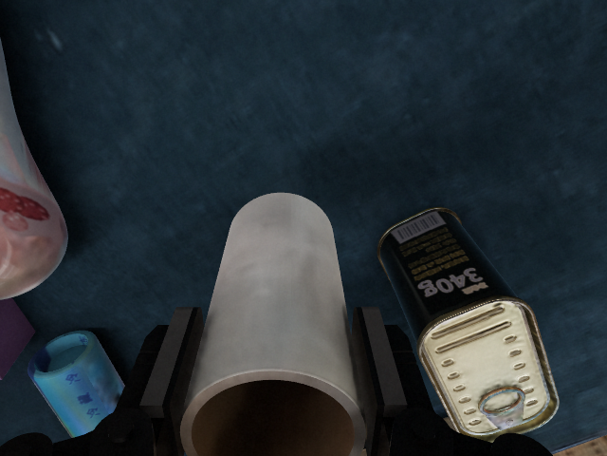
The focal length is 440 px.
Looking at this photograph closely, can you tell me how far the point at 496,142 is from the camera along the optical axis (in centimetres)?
25.5

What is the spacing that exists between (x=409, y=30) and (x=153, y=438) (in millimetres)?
213

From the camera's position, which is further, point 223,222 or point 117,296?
point 117,296

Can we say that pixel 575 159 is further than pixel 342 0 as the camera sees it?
Yes

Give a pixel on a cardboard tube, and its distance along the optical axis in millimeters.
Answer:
[257, 321], 110 millimeters

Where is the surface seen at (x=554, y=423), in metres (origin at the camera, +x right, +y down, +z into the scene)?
(0.213, 0.165, 0.379)

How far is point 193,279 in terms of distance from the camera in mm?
287

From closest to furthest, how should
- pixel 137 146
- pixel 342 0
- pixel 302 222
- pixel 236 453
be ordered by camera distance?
pixel 236 453
pixel 302 222
pixel 342 0
pixel 137 146

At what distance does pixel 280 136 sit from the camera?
0.245 metres

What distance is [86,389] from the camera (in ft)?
0.908

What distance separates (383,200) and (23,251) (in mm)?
197

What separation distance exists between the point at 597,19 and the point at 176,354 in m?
0.255

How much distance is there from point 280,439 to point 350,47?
185mm

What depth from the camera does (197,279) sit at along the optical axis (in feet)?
0.942

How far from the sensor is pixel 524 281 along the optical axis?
0.304 meters

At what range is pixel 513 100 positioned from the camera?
0.244m

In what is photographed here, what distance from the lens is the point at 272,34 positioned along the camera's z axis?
8.64 inches

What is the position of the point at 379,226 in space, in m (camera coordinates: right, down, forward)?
(0.048, -0.001, 0.276)
